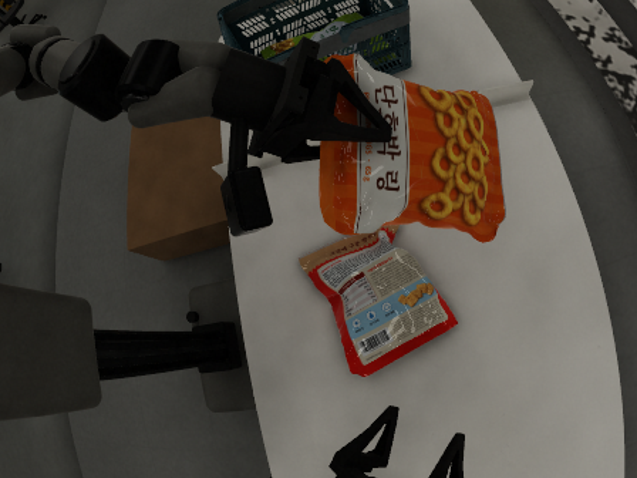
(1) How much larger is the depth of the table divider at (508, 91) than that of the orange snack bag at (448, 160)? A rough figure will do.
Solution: 21 centimetres
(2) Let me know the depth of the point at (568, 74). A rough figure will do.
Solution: 122 centimetres
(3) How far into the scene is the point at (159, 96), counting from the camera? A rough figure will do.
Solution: 22 centimetres
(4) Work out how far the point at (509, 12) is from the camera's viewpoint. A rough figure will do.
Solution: 137 centimetres
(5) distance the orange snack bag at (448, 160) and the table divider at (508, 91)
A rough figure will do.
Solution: 35 centimetres
